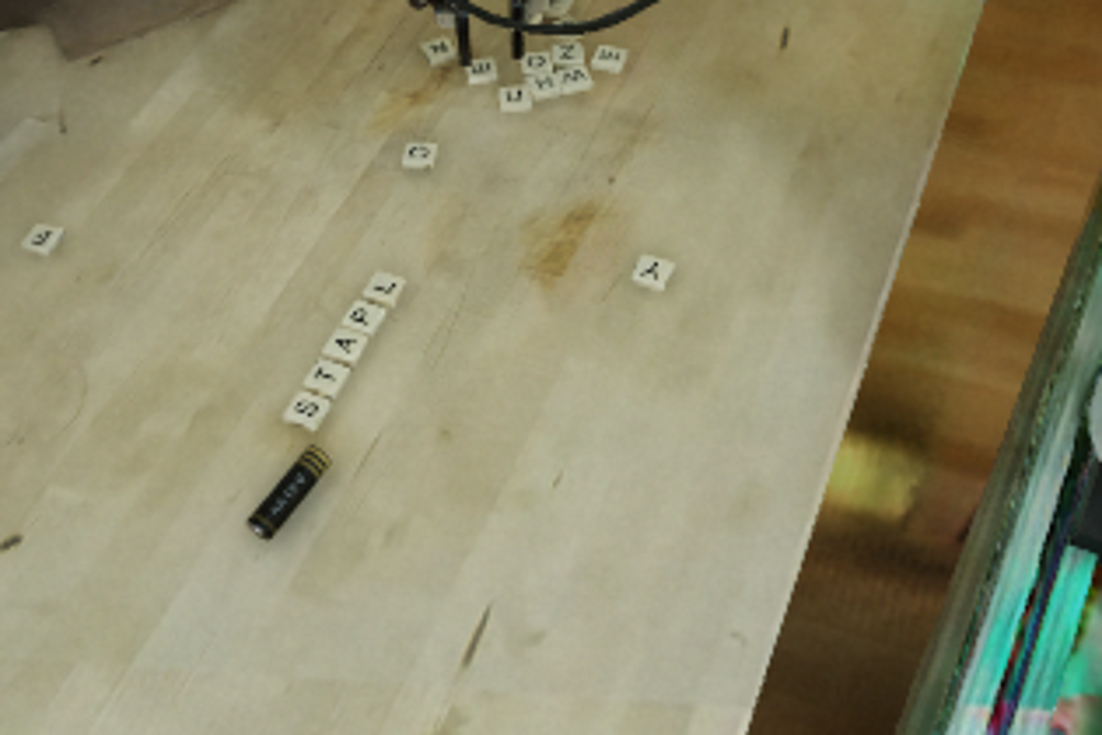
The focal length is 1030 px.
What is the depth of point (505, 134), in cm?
62.7
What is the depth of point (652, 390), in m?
0.519
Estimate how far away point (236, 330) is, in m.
0.564
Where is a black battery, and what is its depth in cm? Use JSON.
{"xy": [281, 509], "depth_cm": 48.7}
